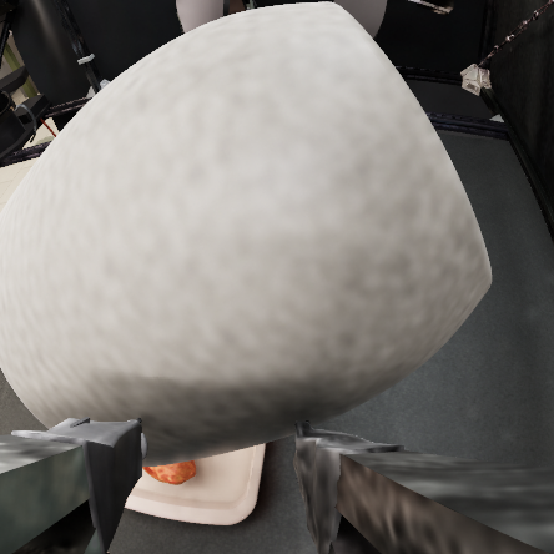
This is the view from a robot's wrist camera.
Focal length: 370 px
| measured fingertip distance to point x=232, y=8 | 18.5 centimeters. |
| point x=414, y=427 L-R distance from jaws | Right by 14.9 centimeters. |
| wrist frame vert delta from the gripper's centerline to point x=414, y=427 | Down by 9.6 centimeters. |
| point x=414, y=427 forward offset from the fingertips along the tool axis | 17.3 centimeters. |
